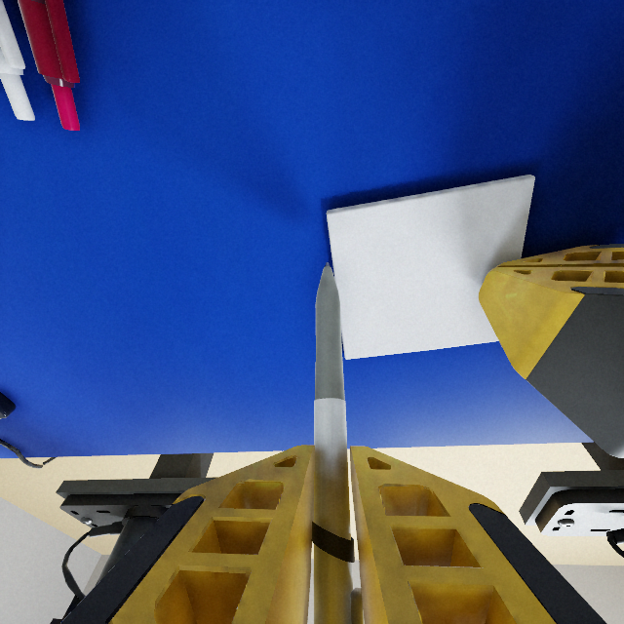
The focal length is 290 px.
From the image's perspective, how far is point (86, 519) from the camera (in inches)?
12.06

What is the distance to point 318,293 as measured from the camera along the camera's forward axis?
110mm

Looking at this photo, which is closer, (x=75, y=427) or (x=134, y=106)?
(x=134, y=106)

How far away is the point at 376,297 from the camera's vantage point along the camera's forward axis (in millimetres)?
136

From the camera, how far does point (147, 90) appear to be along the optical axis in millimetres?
98

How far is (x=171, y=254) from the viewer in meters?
0.134

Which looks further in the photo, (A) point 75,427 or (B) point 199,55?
(A) point 75,427

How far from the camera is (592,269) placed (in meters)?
0.097

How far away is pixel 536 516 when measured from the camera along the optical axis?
10.48 inches

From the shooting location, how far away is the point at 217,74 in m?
0.094

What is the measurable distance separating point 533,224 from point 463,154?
43mm

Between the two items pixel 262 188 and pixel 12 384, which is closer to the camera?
pixel 262 188

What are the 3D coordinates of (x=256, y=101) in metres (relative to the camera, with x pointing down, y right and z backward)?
(-0.071, -0.019, -0.098)

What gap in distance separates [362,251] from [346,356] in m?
0.062

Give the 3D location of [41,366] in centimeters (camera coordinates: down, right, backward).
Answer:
(3.4, -17.2, -18.6)

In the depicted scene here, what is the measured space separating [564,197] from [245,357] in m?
0.162

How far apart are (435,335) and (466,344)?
18mm
